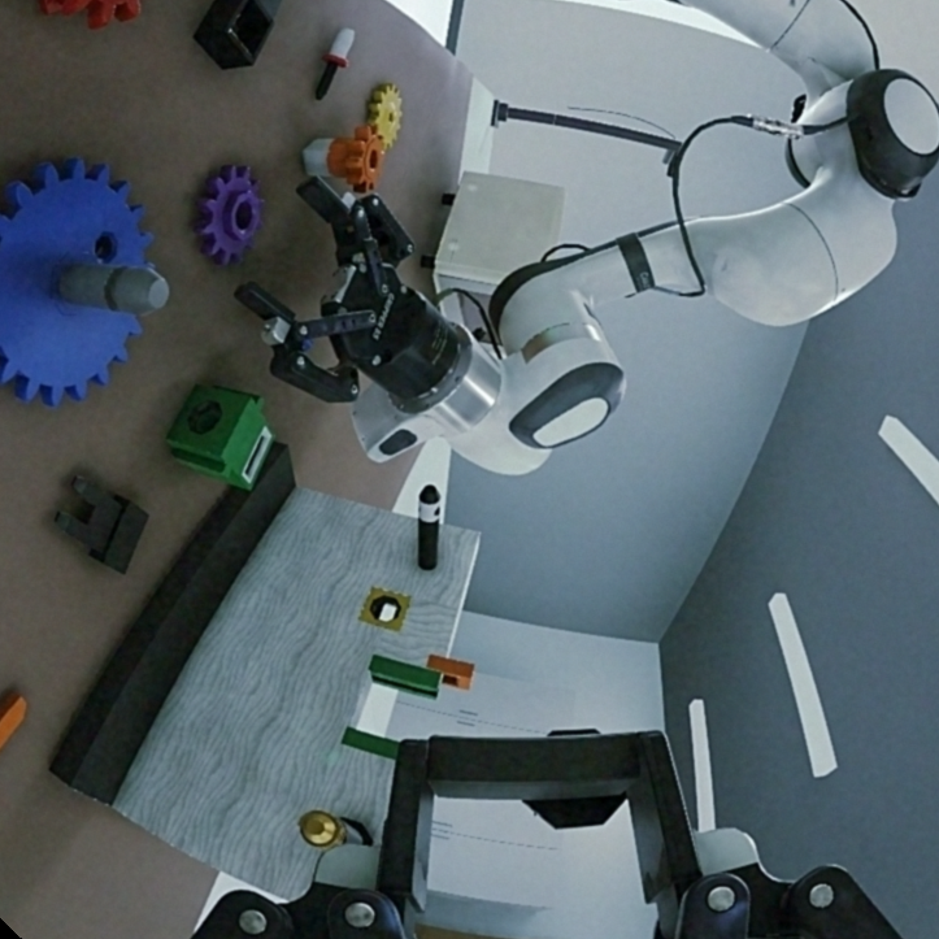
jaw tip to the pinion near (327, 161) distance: 15.5 inches
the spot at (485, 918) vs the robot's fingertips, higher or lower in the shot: lower
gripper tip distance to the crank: 13.7 inches
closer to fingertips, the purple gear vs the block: the block
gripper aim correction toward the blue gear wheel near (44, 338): left 7.6 inches / up 3.5 inches
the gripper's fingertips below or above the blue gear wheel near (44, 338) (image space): below
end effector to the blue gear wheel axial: 3.0 inches
